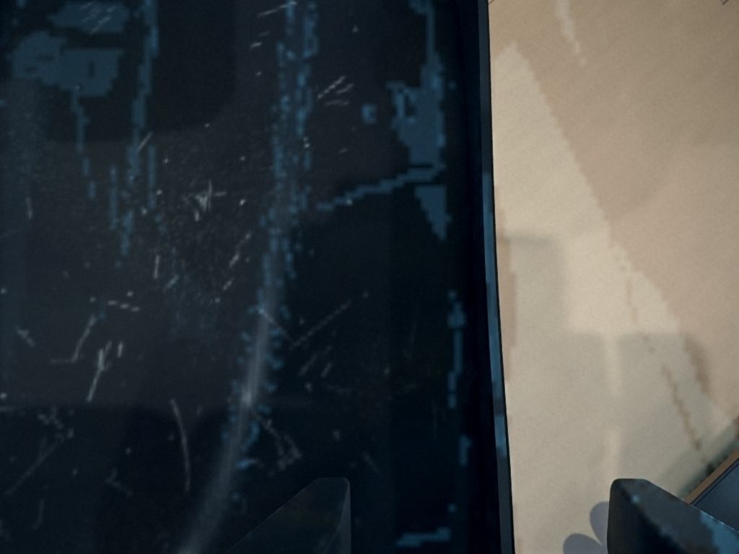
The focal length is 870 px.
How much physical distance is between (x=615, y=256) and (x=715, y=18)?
0.523ft

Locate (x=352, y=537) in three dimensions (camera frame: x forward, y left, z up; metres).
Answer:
(0.135, 0.003, -0.041)

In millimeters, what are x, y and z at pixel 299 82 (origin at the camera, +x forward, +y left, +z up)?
(179, 14, 40)

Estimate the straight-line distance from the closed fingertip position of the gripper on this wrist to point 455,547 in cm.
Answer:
2.1

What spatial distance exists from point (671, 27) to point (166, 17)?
382 mm

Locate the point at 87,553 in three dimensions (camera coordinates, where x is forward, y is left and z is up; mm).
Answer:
(143, 46, -46)

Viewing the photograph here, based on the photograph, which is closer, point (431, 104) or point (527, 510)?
point (431, 104)

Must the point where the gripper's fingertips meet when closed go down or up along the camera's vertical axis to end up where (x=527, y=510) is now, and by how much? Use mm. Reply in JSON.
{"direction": "down", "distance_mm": 81}

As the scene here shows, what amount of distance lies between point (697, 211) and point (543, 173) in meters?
0.08

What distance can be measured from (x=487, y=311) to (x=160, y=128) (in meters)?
0.10

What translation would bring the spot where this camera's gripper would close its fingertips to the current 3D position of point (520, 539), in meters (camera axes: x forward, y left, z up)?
(0.302, -0.058, -0.094)

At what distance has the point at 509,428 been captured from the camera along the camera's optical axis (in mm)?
430

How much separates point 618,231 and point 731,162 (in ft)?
0.24

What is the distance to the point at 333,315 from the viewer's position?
0.15 metres

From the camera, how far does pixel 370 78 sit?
174 mm

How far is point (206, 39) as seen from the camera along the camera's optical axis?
189 mm

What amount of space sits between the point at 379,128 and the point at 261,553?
10.1cm

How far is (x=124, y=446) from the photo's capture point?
151 mm

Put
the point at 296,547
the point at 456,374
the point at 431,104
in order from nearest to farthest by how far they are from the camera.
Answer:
the point at 296,547 → the point at 456,374 → the point at 431,104

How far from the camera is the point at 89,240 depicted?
0.558ft

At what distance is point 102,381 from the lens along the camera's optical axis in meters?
0.16

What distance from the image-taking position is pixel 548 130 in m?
0.48

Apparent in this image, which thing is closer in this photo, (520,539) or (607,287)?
(520,539)

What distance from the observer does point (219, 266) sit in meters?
0.16

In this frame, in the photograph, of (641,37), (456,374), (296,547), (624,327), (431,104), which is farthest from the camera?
(641,37)

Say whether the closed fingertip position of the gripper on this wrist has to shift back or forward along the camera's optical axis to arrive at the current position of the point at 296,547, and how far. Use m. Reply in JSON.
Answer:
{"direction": "back", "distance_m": 0.025}

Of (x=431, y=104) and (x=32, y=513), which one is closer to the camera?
(x=32, y=513)
